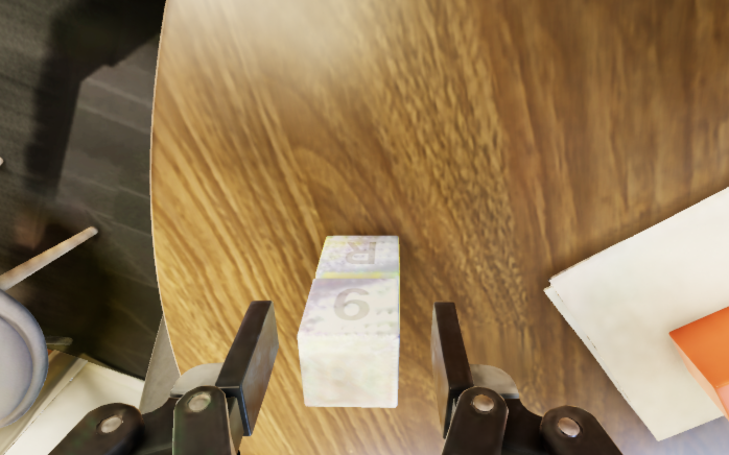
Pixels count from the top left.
Measured in 3D, the distance from the chair at (19, 355) to the spot at (579, 78) is 129.7 cm.
Of the spot at (360, 352) and the white paper napkin at (677, 291), the camera is closer to the spot at (360, 352).
In camera coordinates, the spot at (185, 254) has a depth of 18.5 cm.
Comparing the block at (372, 259) and the chair at (19, 355), the more distant object is the chair.
The camera's distance to the spot at (214, 320) comes out to 20.0 cm.
The spot at (579, 78) lies at roughly 14.4 cm from the camera.
The depth of the spot at (407, 398) is 21.7 cm.
Given the spot at (578, 356) and the spot at (345, 152), the farther one from the lens is the spot at (578, 356).
